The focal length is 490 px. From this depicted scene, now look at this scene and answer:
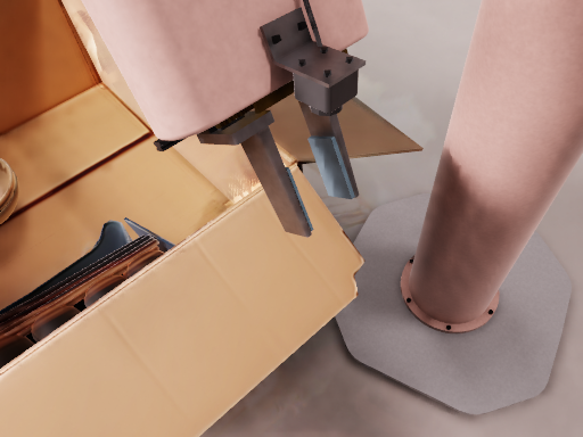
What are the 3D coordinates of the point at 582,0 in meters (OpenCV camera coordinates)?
(0.256, -0.192, 0.431)

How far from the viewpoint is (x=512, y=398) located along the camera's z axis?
3.135 ft

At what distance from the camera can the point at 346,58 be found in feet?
0.757

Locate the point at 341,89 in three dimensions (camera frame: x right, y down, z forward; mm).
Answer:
(23, -61, 231)

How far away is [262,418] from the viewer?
0.994 meters

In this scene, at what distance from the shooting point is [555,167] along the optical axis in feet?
2.013

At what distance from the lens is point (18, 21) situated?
0.798 meters

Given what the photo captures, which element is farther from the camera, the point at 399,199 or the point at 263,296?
the point at 399,199

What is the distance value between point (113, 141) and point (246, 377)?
1.882ft

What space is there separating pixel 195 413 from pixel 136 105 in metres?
0.604

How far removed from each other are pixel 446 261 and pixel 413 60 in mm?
919

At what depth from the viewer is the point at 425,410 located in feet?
3.208

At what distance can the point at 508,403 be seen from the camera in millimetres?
952

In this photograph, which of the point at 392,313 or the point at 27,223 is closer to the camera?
the point at 27,223

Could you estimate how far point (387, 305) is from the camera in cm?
108.4

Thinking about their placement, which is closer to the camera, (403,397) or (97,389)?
(97,389)

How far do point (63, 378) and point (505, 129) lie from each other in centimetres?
53.0

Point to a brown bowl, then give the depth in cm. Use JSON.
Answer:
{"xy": [5, 214], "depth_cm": 73.9}
